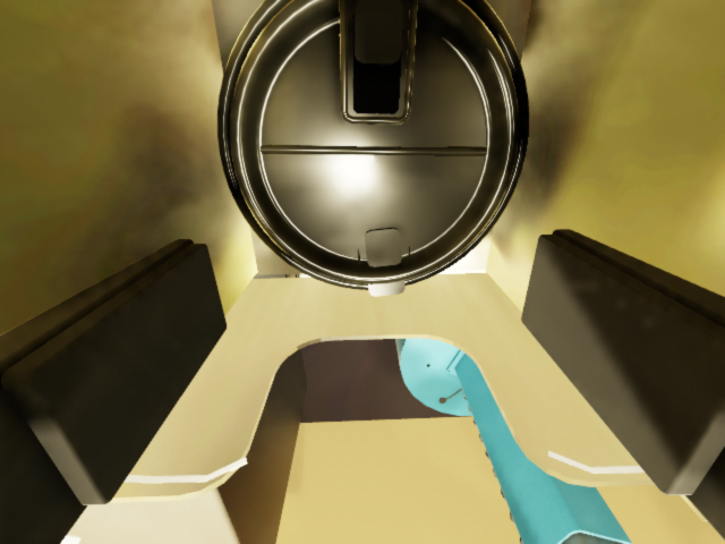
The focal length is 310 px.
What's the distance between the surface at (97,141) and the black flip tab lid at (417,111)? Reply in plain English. approx 69 mm
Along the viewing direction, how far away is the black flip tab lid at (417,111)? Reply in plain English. The black flip tab lid at (417,111) sits about 83 mm away.
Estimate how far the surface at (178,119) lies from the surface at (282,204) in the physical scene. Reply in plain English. Around 32 mm.
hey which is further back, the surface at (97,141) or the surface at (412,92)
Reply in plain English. My answer is the surface at (412,92).
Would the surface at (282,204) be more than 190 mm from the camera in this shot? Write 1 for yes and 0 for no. 0
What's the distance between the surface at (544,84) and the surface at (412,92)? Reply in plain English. They're about 41 mm apart.
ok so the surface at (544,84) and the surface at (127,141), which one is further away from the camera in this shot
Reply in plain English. The surface at (544,84) is the more distant one.
